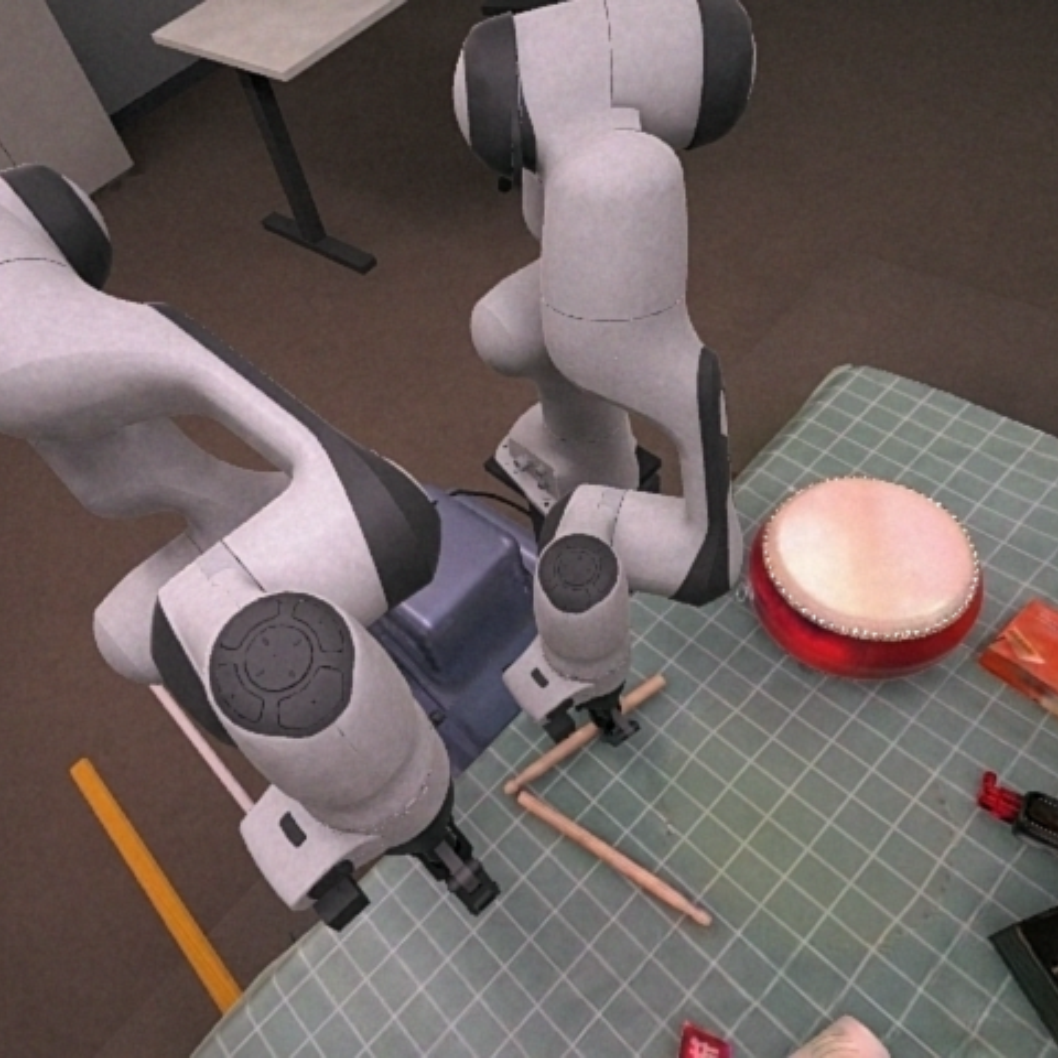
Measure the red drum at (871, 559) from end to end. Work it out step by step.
Physical size: about 23.7 cm
Edge pixels: (828, 676), (900, 485)
Size in pixels = sqrt((900 - 828)^2 + (676 - 485)^2) = 204 px
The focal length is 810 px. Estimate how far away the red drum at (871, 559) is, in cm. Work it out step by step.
Distance from the camera = focal length * physical size / size in pixels = 810 * 23.7 / 204 = 94.1 cm
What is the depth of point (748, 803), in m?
0.893
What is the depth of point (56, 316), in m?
0.485
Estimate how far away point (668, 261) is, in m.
0.569
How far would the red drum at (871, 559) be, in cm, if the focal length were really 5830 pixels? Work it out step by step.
Distance from the camera = focal length * physical size / size in pixels = 5830 * 23.7 / 204 = 677.3 cm
